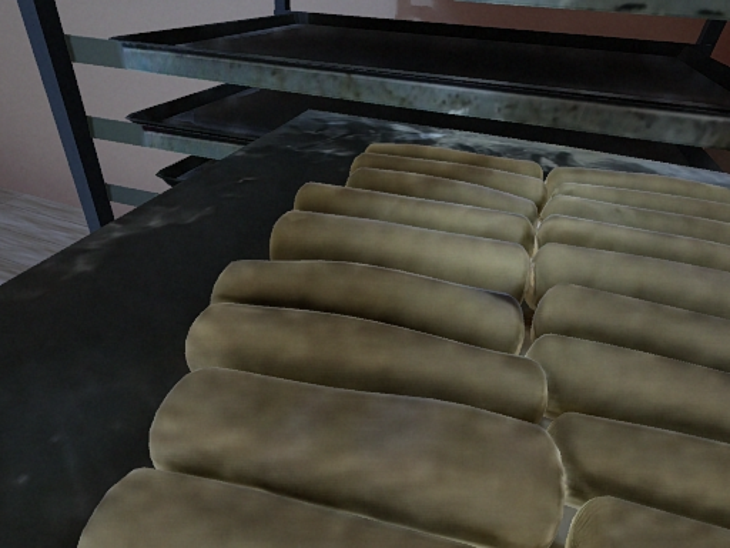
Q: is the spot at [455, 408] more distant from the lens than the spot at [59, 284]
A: No.
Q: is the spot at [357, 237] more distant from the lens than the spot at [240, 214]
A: No.
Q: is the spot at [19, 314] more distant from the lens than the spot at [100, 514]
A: Yes.
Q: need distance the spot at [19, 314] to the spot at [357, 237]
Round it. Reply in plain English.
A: Approximately 0.12 meters.
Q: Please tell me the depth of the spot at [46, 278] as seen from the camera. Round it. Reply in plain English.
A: About 0.17 meters.
